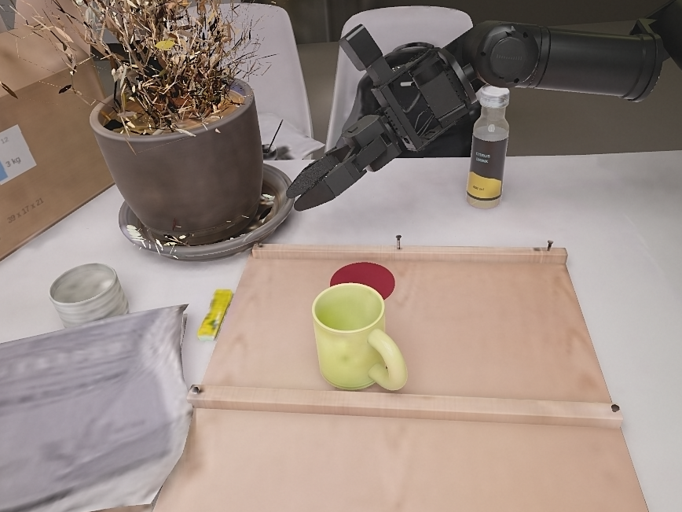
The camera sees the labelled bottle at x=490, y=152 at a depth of 84.5cm.
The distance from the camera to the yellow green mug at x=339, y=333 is 56.9cm.
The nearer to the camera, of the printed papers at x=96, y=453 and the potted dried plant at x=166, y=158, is the printed papers.
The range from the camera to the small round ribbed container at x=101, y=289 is 73.3cm.
